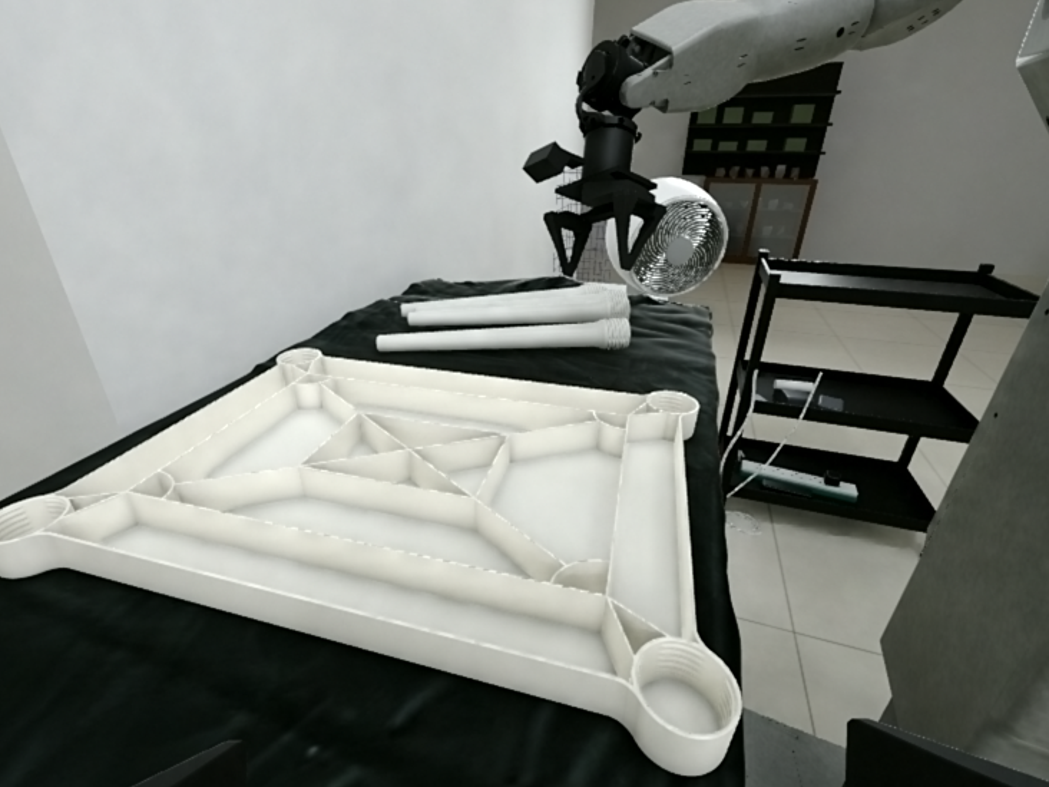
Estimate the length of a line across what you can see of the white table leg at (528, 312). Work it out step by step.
True size ≈ 42.0 cm
Edges: (408, 318), (630, 308)
Apparent size = sqrt((630 - 408)^2 + (318 - 308)^2) = 222 px
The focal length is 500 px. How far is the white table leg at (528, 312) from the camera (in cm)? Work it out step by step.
Depth = focal length * true size / apparent size = 500 * 42.0 / 222 = 94.6 cm
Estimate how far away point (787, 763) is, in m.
0.73
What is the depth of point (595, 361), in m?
0.80
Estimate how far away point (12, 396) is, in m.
0.64
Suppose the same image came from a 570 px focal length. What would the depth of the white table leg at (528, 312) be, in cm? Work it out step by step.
Depth = focal length * true size / apparent size = 570 * 42.0 / 222 = 107.8 cm
